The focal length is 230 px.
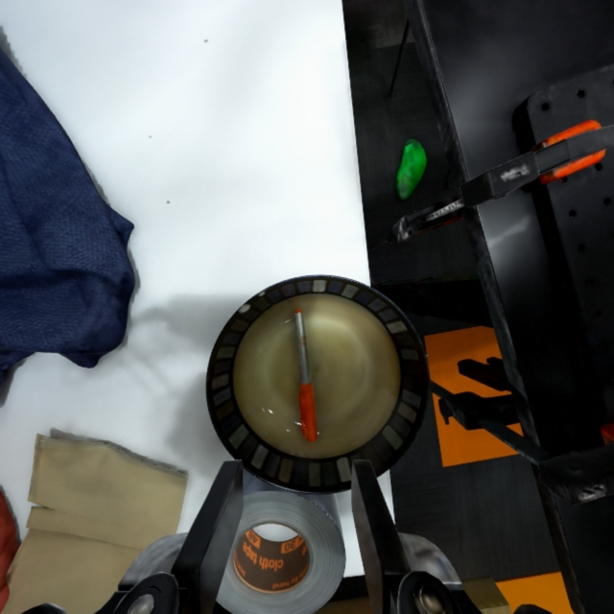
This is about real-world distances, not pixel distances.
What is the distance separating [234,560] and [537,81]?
0.489 metres

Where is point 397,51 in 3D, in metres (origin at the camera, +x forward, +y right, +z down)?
(0.917, 0.364, -1.027)

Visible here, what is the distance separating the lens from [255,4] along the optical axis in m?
0.239

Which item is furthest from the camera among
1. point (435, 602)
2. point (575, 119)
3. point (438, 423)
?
point (438, 423)

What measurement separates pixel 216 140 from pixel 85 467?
397mm

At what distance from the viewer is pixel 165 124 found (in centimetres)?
24.6

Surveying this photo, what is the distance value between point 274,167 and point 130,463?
0.372 meters

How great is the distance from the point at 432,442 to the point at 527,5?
1264 mm

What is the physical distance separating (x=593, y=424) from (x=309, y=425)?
0.774ft

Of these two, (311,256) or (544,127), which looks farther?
(311,256)

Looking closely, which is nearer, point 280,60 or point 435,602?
point 435,602

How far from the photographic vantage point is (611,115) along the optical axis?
0.520ft

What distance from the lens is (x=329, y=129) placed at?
9.75 inches

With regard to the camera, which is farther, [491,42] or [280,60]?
[280,60]

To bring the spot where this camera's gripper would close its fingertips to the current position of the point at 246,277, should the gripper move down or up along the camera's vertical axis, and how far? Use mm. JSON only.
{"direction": "up", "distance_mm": 103}

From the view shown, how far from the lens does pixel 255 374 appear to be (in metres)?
0.244

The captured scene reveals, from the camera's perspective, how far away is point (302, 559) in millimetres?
247

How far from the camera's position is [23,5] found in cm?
23.7

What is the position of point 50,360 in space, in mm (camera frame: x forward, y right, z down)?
(262, -294, 61)

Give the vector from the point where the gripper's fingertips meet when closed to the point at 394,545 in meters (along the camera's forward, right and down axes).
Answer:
(-0.034, 0.027, -0.008)

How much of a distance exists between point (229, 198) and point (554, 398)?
0.351 meters

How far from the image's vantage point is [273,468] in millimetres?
218

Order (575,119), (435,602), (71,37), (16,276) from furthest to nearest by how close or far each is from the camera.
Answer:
(71,37) → (16,276) → (575,119) → (435,602)

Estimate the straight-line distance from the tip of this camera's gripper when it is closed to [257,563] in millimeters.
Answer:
269

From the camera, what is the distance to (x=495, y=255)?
6.92 inches

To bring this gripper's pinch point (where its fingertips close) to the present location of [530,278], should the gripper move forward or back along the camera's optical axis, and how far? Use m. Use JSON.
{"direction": "forward", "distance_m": 0.084}

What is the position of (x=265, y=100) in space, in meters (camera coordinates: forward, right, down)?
(0.245, -0.045, -0.222)
